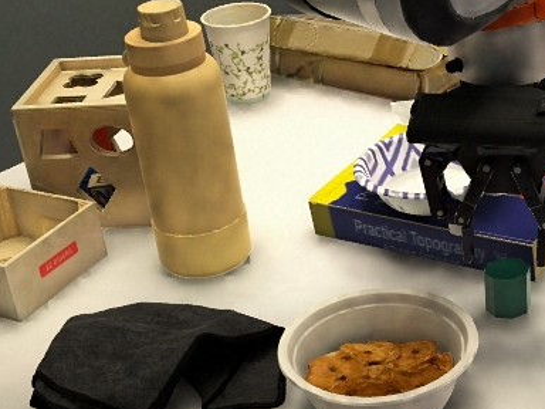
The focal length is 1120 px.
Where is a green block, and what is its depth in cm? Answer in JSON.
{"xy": [503, 279], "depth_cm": 96.2}
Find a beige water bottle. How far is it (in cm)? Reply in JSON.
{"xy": [202, 199], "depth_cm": 104.2}
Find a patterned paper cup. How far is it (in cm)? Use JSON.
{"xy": [241, 30], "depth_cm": 137.7}
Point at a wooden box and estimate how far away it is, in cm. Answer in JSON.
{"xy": [0, 229], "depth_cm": 117.9}
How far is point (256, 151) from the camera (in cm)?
132.8
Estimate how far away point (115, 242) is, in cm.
117.0
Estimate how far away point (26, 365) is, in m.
0.991
